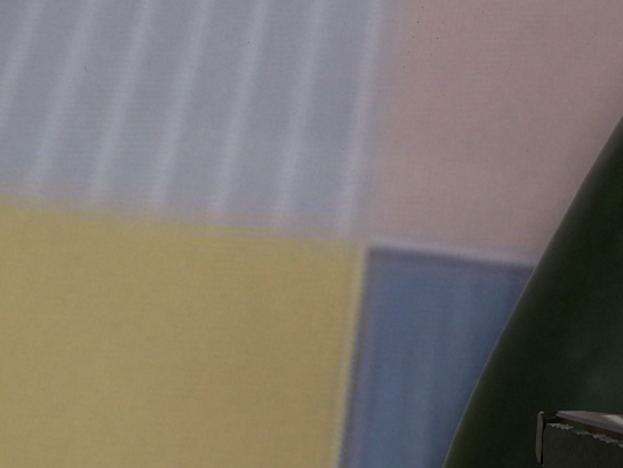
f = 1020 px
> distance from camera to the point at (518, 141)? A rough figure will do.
22 centimetres.
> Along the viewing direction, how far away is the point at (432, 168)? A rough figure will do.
22 centimetres.
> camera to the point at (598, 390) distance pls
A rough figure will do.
15 centimetres.
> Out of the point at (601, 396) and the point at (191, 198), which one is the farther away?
The point at (191, 198).
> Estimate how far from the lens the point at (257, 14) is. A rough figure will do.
24 centimetres.
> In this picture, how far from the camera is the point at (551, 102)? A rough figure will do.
23 centimetres.
